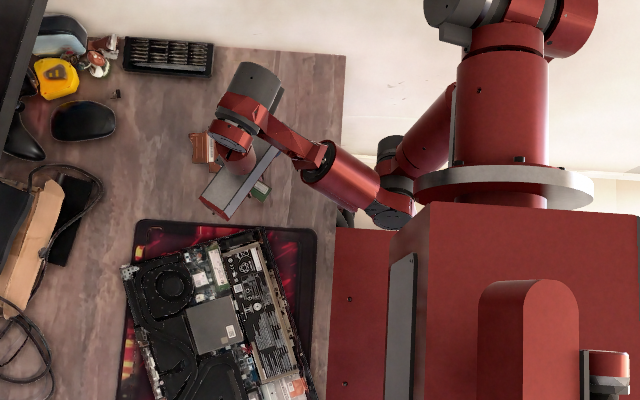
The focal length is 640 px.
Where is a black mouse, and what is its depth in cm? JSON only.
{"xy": [94, 125], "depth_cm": 112.9}
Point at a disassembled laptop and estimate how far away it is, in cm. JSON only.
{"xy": [255, 291], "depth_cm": 108.2}
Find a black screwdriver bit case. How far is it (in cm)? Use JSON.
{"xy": [168, 50], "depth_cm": 116.8}
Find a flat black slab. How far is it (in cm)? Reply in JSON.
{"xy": [69, 185], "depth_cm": 112.5}
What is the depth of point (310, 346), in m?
1.089
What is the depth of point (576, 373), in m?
0.378
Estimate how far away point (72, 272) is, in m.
1.105
